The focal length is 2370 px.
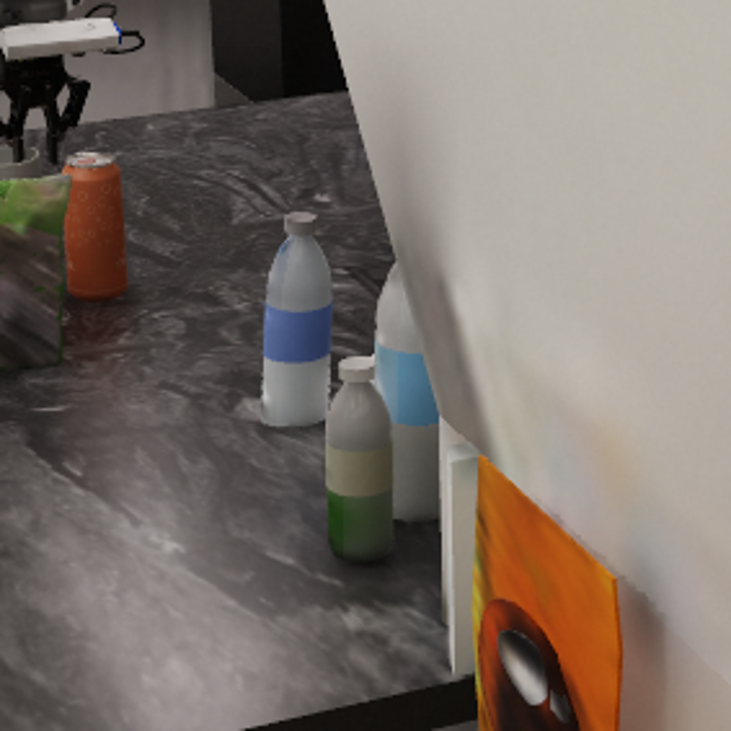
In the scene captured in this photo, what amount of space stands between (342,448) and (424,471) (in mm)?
118

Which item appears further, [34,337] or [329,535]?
[34,337]

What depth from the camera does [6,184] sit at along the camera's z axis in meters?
2.403

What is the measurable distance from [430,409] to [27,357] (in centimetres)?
56.3

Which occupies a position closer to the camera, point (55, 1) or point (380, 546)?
point (380, 546)

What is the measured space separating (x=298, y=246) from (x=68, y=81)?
2.321ft

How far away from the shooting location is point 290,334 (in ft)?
7.350

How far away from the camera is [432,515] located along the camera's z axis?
208.2cm

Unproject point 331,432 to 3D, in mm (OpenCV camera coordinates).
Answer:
(-28, 56, 1977)

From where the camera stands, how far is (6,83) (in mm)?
2783

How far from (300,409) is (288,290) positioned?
0.410ft

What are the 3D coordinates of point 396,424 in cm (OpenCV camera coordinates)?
(2.7, 5.1, 205.6)

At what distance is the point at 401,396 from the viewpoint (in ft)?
6.704

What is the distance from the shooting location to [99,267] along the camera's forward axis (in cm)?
260.0

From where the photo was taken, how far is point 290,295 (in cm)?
222.4

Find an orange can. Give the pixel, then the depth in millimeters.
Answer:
[89, 192], 2567 millimeters

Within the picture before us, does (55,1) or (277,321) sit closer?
(277,321)

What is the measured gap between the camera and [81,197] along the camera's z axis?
101.18 inches

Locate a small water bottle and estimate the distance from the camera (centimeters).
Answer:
[295, 350], 224.7 centimeters
